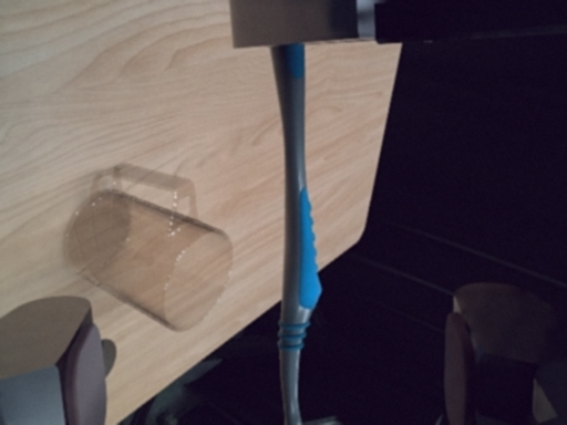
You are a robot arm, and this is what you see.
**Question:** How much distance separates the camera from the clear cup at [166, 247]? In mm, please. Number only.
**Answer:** 439

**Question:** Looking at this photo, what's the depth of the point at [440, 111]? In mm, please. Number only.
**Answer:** 1817

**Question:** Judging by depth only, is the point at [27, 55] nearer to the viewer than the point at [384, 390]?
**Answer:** Yep

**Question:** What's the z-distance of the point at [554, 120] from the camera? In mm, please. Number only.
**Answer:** 1628

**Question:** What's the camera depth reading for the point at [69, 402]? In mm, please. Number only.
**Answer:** 150

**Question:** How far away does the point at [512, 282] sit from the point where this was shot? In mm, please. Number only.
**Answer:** 1824

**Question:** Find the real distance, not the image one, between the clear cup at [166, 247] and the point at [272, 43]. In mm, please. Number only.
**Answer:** 300

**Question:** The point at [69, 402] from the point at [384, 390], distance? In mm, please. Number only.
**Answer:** 1969

